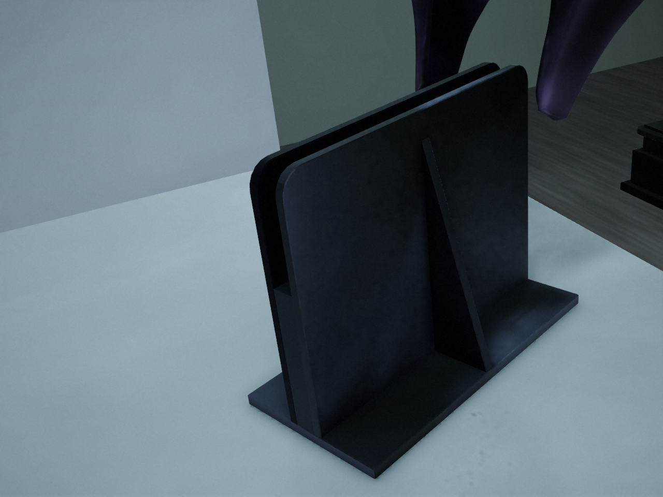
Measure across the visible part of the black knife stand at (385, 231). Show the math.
Physical size ≈ 13.2 cm
Edges: (339, 124), (460, 405)
Size in the image = √((460 - 339)² + (405 - 124)²) = 306 px
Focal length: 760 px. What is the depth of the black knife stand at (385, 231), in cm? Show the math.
Depth = focal length × physical size / size in the image = 760 × 13.2 / 306 = 32.8 cm
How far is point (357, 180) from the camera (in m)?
0.294
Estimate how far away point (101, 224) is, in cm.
56.4
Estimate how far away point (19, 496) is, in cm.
31.7
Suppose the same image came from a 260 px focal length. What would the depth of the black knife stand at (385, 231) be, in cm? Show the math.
Depth = focal length × physical size / size in the image = 260 × 13.2 / 306 = 11.2 cm
